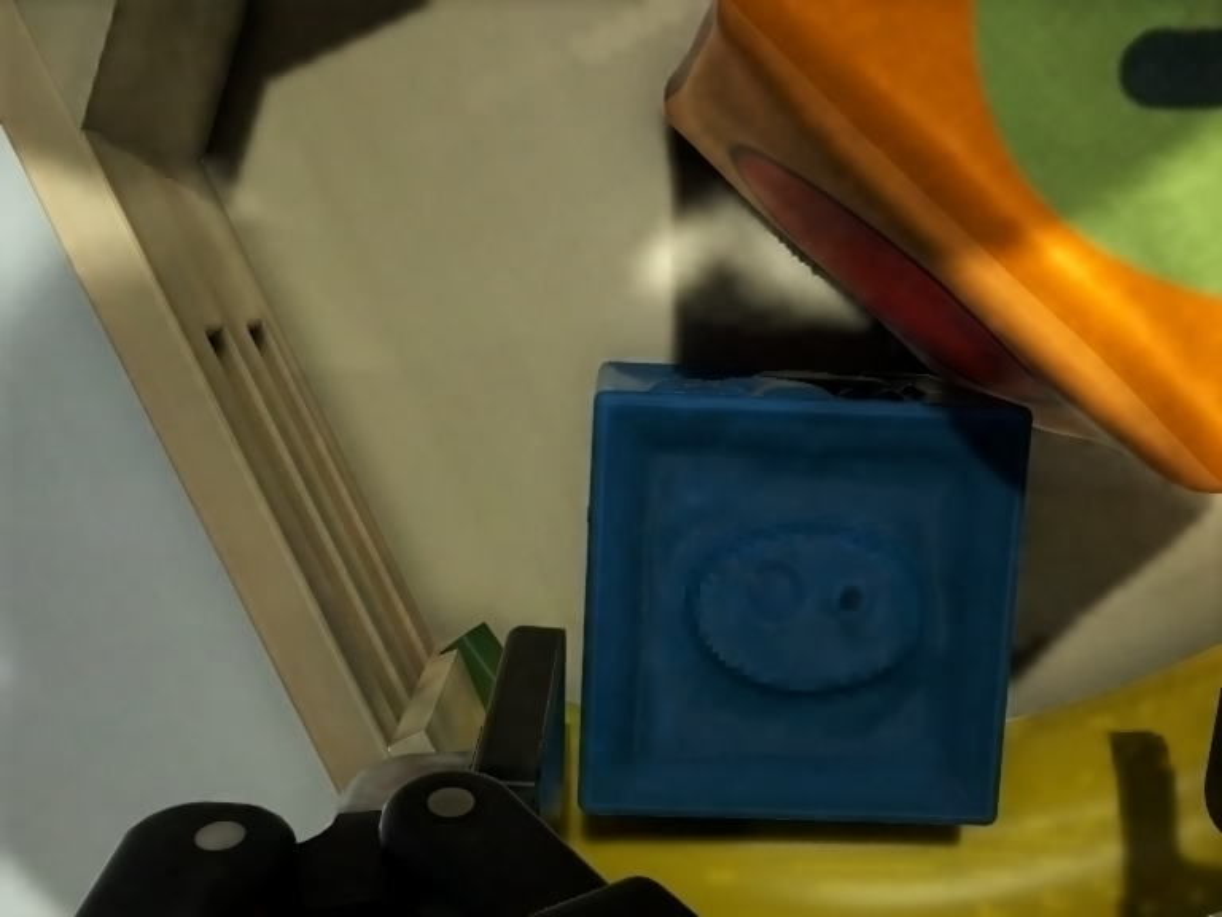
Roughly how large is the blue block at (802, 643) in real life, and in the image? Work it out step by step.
Real size ≈ 6.2 cm
Edge pixels: (795, 819), (813, 369)
Apparent size = sqrt((813 - 795)^2 + (819 - 369)^2) = 450 px
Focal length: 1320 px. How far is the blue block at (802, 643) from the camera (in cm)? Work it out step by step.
Distance from the camera = focal length * real size / apparent size = 1320 * 6.2 / 450 = 18.2 cm
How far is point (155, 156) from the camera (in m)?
0.185
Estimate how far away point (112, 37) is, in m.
0.161
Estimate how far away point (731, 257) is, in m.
0.211
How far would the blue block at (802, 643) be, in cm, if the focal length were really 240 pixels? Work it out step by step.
Distance from the camera = focal length * real size / apparent size = 240 * 6.2 / 450 = 3.3 cm
